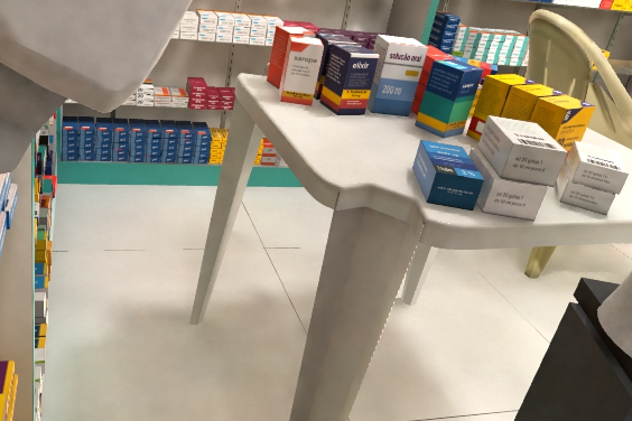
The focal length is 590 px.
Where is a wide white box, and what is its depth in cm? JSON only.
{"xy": [510, 141], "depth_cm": 77.6}
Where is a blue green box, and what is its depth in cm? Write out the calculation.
Location: (459, 89)
Endpoints: (435, 135), (459, 61)
Span in the image = √((459 − 435)² + (135 − 61)²) = 78 px
Physical span ≈ 13.7 cm
Distance = focal length × physical span ÷ span in the image = 590 × 13.7 ÷ 78 = 103.6 cm
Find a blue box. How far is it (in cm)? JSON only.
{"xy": [442, 183], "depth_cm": 79.6}
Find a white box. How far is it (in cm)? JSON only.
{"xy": [591, 164], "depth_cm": 84.5}
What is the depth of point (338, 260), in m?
0.87
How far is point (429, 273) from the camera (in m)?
2.01
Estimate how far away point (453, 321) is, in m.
1.78
